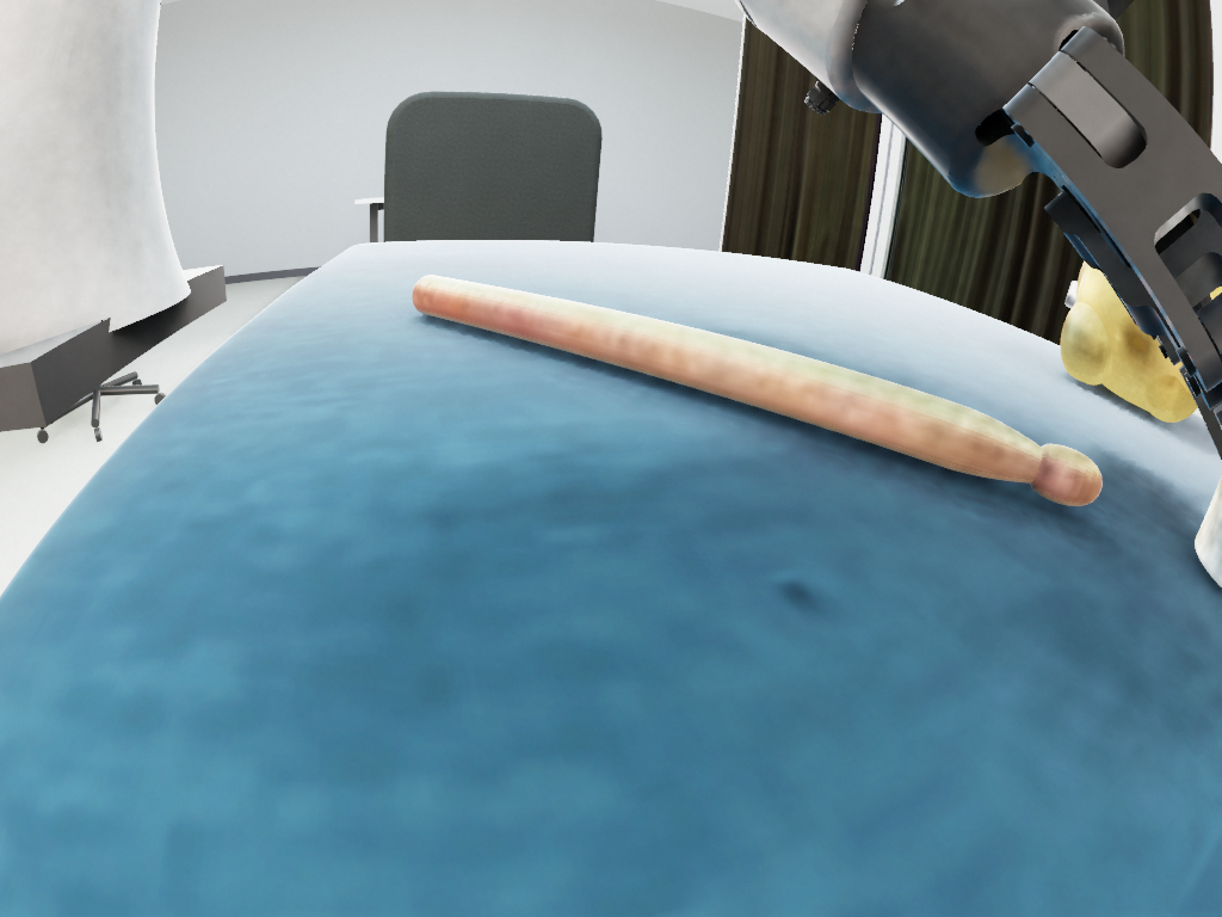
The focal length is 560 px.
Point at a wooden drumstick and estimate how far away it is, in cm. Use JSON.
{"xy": [781, 376], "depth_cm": 13.5}
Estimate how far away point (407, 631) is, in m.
0.066
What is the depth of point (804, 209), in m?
0.943
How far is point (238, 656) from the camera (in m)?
0.057
